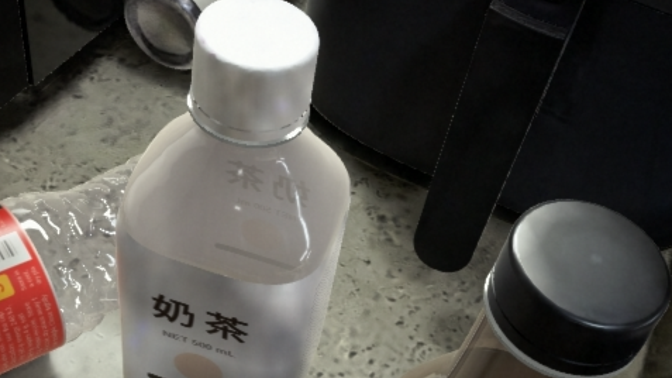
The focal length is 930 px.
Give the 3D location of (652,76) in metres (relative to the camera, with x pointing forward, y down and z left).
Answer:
(0.411, -0.051, -0.143)

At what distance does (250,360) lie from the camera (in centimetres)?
27.9

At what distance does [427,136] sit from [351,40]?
6.2 centimetres

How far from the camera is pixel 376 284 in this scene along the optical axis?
0.464 m

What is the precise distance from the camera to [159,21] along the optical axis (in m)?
0.540

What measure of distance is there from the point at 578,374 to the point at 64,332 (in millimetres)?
247

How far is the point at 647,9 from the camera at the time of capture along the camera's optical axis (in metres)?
0.392

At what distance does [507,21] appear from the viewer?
14.34 inches

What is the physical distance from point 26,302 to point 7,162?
13.8 cm

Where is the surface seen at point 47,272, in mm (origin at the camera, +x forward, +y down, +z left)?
(371, 33, 110)

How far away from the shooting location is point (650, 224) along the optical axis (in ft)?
1.551

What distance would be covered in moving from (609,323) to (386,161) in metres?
0.337

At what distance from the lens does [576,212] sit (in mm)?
207

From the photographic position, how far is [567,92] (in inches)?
17.04

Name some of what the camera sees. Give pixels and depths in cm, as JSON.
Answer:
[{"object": "empty clear plastic bottle", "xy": [30, 292], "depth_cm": 36.7}, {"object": "milk tea bottle", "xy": [228, 364], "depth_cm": 28.3}]
